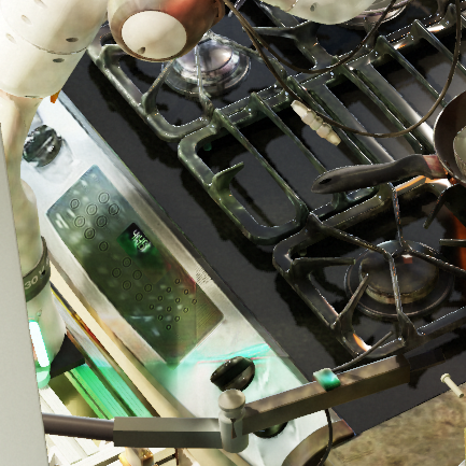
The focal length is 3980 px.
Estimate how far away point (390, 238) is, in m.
4.637
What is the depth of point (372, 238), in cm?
463.8
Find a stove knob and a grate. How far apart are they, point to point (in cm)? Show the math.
Stove knob: at (242, 373), depth ≈ 449.5 cm
Grate: at (208, 132), depth ≈ 473.4 cm
Difference in the image plane ≈ 27.8 cm
Depth difference = 473.4 - 449.5 = 23.9 cm
Distance = √(difference in the image plane² + depth difference²) = √(27.8² + 23.9²) = 36.7 cm
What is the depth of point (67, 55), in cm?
424.5
